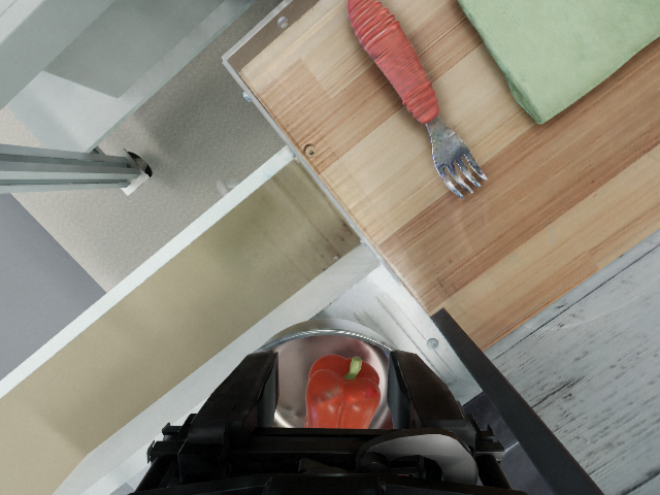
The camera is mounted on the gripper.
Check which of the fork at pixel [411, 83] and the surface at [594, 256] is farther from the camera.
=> the surface at [594, 256]
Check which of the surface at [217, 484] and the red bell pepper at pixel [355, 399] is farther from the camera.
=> the red bell pepper at pixel [355, 399]
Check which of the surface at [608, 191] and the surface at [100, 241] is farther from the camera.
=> the surface at [100, 241]
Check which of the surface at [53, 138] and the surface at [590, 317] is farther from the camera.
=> the surface at [53, 138]
